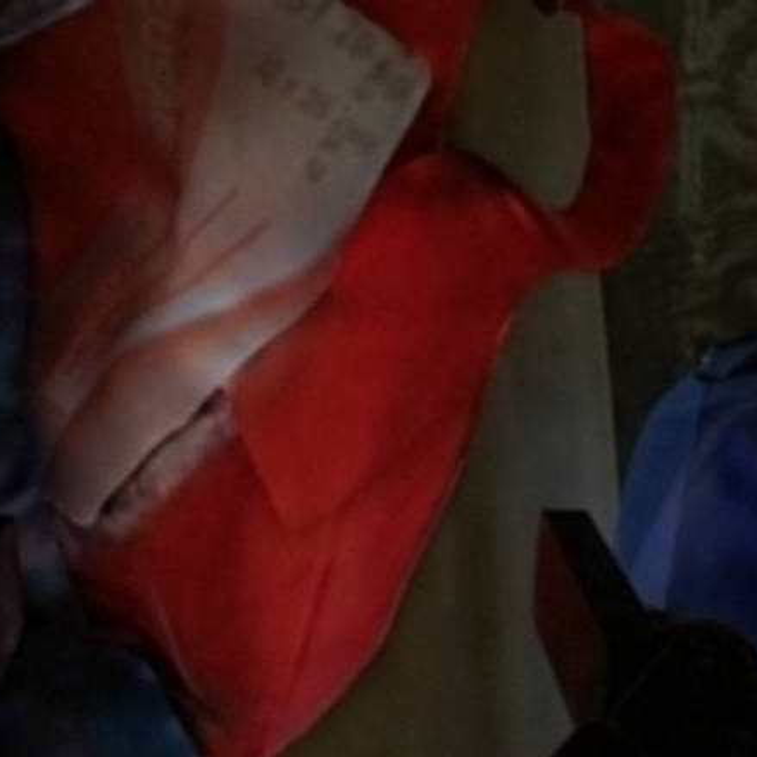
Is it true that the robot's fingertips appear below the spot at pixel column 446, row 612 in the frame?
no
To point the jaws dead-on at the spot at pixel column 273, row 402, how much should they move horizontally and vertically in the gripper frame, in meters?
left: 0.005 meters; down: 0.021 meters
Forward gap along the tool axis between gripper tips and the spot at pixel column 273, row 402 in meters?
roughly 0.119 meters
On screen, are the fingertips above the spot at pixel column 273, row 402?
no
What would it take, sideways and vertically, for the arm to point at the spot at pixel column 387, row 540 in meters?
right: 0.033 meters; down: 0.080 meters
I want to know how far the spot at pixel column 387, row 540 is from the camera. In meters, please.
roughly 0.323 meters
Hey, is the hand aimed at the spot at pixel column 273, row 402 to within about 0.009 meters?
no
